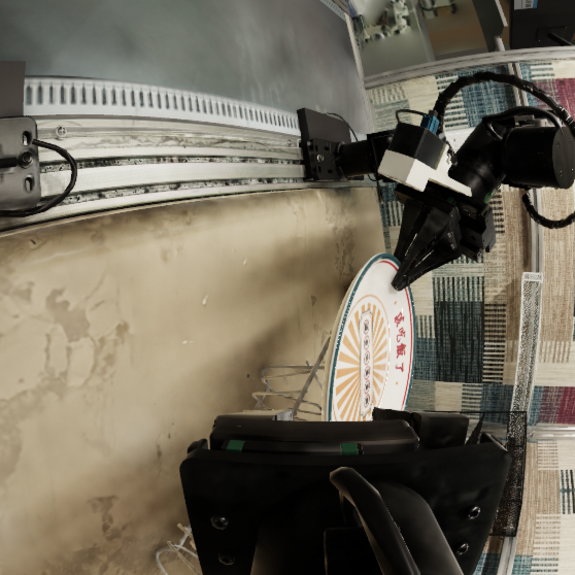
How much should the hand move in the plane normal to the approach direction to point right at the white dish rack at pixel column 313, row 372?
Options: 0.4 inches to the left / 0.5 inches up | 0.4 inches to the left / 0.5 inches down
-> 0.4 inches to the left / 0.5 inches down
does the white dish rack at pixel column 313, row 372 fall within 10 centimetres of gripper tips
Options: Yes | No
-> No
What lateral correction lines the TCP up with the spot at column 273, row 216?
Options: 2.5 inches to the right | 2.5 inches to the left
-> 2.5 inches to the left
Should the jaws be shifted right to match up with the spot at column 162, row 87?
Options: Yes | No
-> No
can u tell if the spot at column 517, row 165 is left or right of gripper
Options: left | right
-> right
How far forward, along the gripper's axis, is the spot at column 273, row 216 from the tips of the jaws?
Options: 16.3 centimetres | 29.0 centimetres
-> 29.0 centimetres
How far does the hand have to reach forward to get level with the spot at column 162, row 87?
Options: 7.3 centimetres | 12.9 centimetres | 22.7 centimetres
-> 12.9 centimetres
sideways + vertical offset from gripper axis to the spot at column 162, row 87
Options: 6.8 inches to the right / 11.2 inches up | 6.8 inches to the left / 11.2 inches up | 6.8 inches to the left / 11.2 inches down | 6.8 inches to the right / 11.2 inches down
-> 6.8 inches to the left / 11.2 inches up
